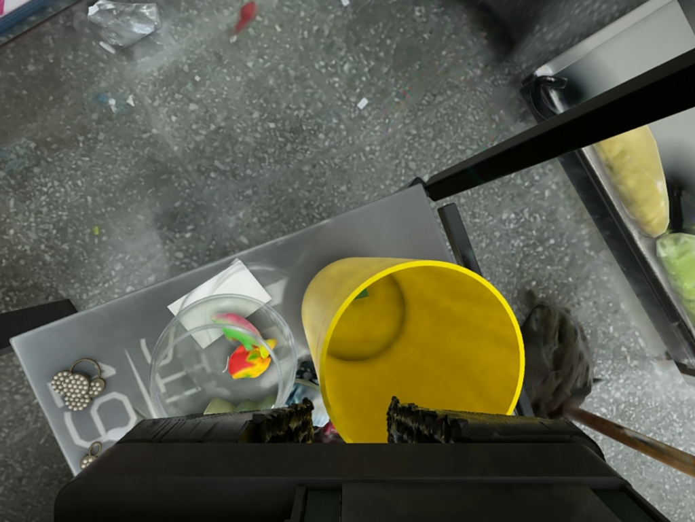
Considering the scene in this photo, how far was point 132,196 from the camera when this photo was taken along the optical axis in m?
0.635

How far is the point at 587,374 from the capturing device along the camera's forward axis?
71.3 cm

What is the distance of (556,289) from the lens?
0.740 m

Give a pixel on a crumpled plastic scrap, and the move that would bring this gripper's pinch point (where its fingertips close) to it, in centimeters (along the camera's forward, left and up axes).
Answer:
(117,28), offset (44.6, 34.0, 39.6)

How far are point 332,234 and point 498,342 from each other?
0.528 feet

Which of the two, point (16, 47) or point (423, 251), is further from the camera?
point (16, 47)

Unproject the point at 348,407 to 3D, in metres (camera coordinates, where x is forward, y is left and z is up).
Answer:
(0.193, -0.001, -0.072)

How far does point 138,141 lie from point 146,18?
0.181 metres

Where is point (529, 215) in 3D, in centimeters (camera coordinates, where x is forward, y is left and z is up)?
(72.7, -33.5, 8.3)

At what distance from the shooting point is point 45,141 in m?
0.615

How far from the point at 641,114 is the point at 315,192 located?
1.771ft

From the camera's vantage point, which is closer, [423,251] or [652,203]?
[423,251]

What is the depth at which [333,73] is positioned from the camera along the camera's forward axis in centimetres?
66.9

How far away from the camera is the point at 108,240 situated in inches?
24.93

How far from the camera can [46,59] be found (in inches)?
24.04

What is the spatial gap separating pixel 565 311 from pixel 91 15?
2.995ft

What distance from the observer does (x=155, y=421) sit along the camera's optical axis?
2.42 inches

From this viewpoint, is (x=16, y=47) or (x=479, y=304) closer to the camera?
(x=479, y=304)
